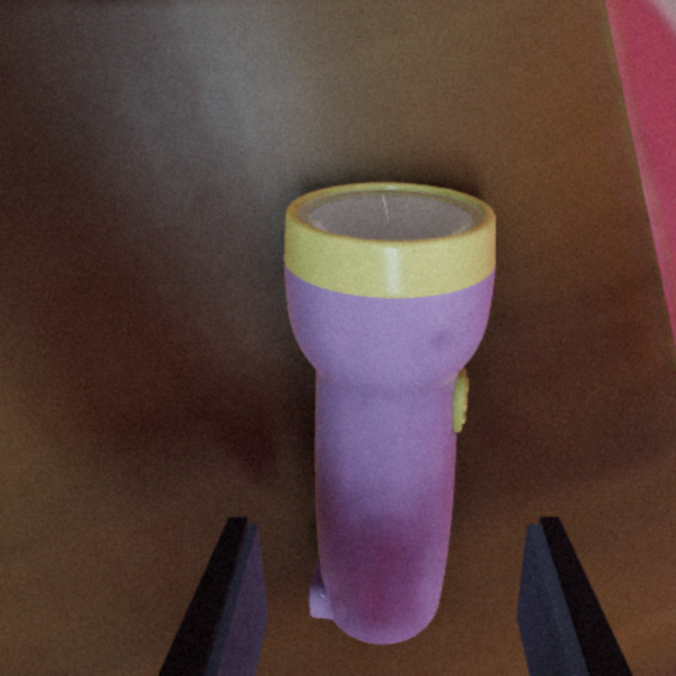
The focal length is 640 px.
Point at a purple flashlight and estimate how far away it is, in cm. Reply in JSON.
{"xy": [386, 371], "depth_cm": 12.5}
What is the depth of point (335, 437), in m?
0.143
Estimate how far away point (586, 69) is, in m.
0.151
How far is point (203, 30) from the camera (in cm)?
13.4
